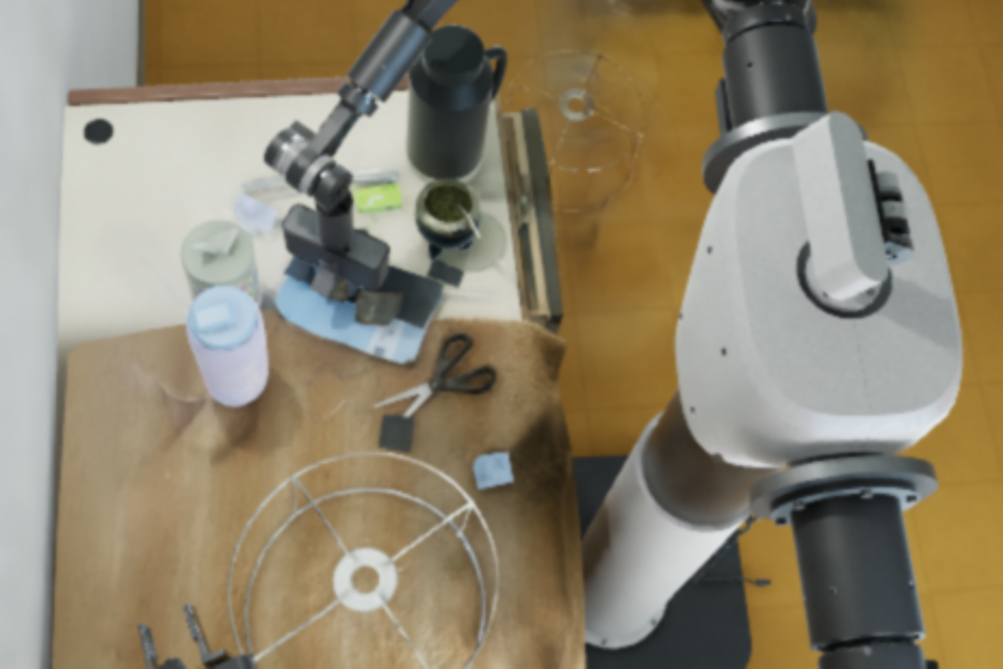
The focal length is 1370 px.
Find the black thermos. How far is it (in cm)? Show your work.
Pixel: (432, 150)
Endpoints: (407, 111), (489, 116)
Span in pixels = √((489 - 407)² + (116 - 111)²) = 82 px
Physical span ≈ 11.6 cm
Depth = focal length × physical span / span in pixels = 1370 × 11.6 / 82 = 193.8 cm
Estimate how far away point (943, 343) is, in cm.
125.2
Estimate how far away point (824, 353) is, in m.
1.233
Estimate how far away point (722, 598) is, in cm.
255.3
